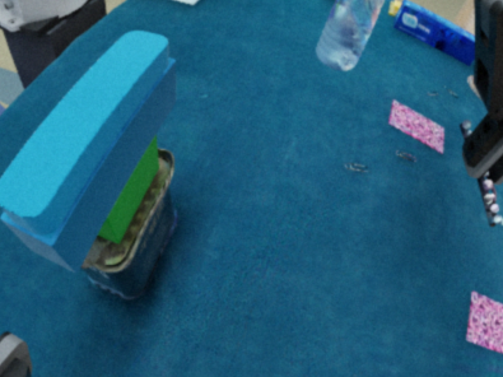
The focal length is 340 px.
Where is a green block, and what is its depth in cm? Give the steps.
Location: (131, 192)
Edges: (108, 239), (157, 145)
Size in pixels = √((157 − 108)² + (239 − 145)²) = 106 px
Actual size ≈ 6.5 cm
Distance from the camera = focal length × actual size / size in pixels = 340 × 6.5 / 106 = 20.8 cm
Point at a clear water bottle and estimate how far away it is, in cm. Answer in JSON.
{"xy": [343, 41], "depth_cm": 40.6}
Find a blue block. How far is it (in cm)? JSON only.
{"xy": [111, 117], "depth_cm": 13.7}
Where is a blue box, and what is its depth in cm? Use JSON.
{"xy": [461, 49], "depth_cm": 54.1}
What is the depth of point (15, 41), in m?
0.46
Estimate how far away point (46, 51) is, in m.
0.46
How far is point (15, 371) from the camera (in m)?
0.07
